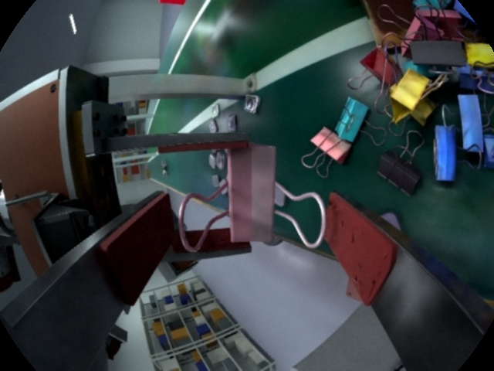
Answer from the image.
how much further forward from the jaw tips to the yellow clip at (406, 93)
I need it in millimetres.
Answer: Something like 57 mm.
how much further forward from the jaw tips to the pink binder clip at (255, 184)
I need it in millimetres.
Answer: Around 20 mm forward.
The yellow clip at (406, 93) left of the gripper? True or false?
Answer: False
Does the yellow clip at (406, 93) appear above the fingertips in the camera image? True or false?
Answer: True.
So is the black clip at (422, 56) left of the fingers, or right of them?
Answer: I'm going with right.
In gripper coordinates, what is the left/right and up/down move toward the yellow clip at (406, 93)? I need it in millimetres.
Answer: You'd move 132 mm right and 78 mm up.
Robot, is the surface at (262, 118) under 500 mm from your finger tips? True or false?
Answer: True
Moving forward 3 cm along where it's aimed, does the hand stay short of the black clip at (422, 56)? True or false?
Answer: True
